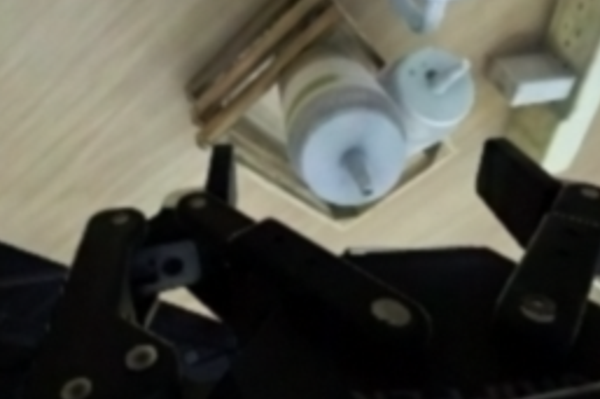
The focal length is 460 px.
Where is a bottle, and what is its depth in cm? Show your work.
Pixel: (332, 71)
Endpoints: (282, 124), (380, 86)
Apparent size = √((380 − 282)² + (124 − 86)²) = 105 px
Real size ≈ 4.1 cm
Depth = focal length × real size ÷ apparent size = 460 × 4.1 ÷ 105 = 18.0 cm
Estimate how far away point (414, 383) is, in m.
0.071
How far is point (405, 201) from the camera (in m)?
0.470
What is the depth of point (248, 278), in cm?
9.7
